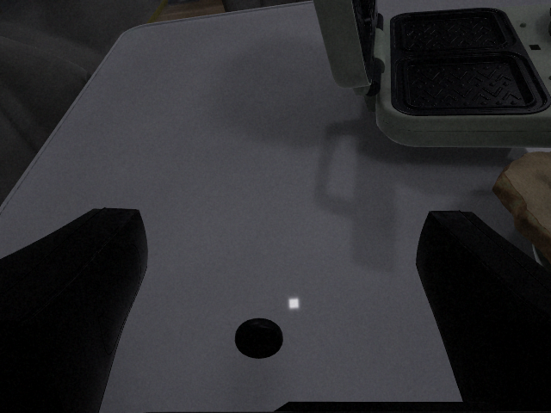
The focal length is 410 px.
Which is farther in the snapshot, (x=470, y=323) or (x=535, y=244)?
(x=535, y=244)

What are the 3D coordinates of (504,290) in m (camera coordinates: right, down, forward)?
(0.046, 0.017, 0.081)

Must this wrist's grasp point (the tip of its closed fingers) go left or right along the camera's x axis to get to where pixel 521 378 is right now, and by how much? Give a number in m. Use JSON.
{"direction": "right", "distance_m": 0.041}

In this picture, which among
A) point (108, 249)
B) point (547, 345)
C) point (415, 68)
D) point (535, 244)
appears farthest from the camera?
point (415, 68)

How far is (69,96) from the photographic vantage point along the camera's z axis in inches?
28.01

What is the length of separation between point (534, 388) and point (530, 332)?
0.037 ft

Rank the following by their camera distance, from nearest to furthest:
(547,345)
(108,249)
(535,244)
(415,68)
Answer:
(547,345)
(108,249)
(535,244)
(415,68)

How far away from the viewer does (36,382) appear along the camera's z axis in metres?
0.064

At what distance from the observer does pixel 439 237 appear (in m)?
0.107

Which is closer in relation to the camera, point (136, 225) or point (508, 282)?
point (508, 282)

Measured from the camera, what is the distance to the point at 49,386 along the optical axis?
6.5 centimetres

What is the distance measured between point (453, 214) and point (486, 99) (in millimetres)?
321

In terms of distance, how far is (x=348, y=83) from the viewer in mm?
362

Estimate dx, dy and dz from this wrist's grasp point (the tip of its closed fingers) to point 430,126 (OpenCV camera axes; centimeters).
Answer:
(13.8, -8.1, 24.8)

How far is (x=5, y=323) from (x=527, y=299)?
8.8 cm

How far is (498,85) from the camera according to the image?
0.395m

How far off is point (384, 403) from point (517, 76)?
0.457 metres

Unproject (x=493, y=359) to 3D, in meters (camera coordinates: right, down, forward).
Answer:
(0.044, 0.031, 0.082)

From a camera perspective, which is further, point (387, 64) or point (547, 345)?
point (387, 64)

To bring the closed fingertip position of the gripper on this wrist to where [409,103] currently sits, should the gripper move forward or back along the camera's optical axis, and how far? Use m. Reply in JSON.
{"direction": "forward", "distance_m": 0.261}

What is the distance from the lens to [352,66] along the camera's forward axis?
34.6 cm

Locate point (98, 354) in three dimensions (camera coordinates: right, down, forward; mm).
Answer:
(-36, 30, 83)

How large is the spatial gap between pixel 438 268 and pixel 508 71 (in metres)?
0.394

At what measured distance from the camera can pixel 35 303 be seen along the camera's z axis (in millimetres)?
64

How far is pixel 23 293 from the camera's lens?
6.7cm

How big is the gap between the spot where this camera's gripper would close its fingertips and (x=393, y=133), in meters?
0.303
